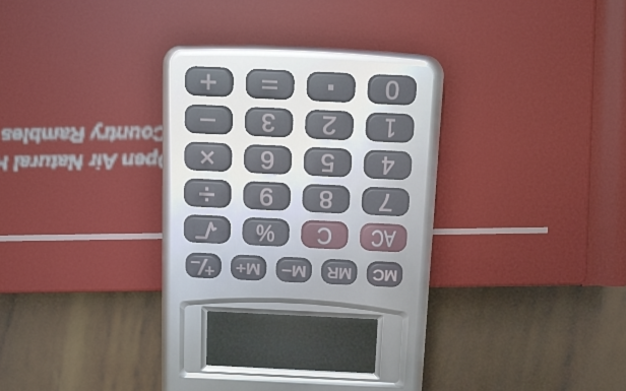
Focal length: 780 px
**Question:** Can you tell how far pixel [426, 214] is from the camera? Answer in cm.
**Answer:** roughly 16.2 cm

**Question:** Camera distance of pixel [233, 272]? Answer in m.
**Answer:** roughly 0.165 m

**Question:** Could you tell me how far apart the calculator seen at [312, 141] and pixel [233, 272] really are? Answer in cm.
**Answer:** roughly 3.2 cm

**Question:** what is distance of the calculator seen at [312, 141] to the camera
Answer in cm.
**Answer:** roughly 16.1 cm

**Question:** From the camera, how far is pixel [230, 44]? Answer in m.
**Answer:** roughly 0.159 m

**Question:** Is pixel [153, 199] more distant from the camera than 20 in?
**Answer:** no

